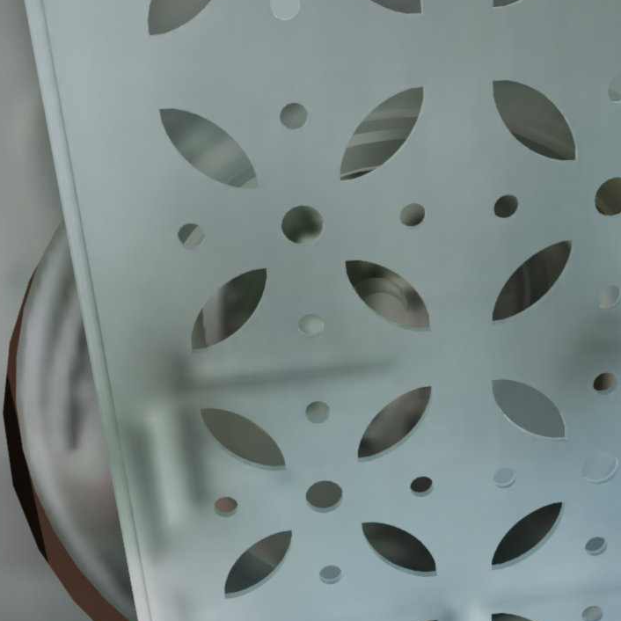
**How far into the scene is pixel x=135, y=173, counting from the camera? Reply in plain English.**
I'd estimate 4.8 inches.

**Who is nearer to the camera, pixel x=217, y=195 or pixel x=450, y=513? Reply in plain English.**
Pixel x=217, y=195.

**Check: pixel x=113, y=124 nearer than 2 inches to camera?**
No.

**How far away from the viewer does pixel x=53, y=171 sit? Reply in plain English.**
5.2 inches or so.

**Pixel x=494, y=354 is how far from the camera? Reply in plain English.**
Maybe 5.3 inches.

**Check whether the distance from the camera to pixel x=444, y=493 exceeds 7.1 inches.**
No.

